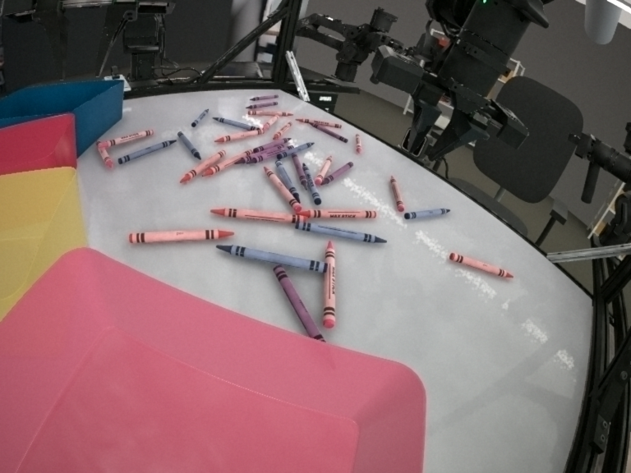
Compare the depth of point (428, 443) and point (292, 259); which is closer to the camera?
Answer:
Point (428, 443).
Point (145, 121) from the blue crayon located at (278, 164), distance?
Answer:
Roughly 269 mm.
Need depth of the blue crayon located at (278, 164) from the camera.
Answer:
Roughly 365 mm.
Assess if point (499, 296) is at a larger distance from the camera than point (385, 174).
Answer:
No.
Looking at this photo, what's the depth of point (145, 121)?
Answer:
Roughly 419 mm.
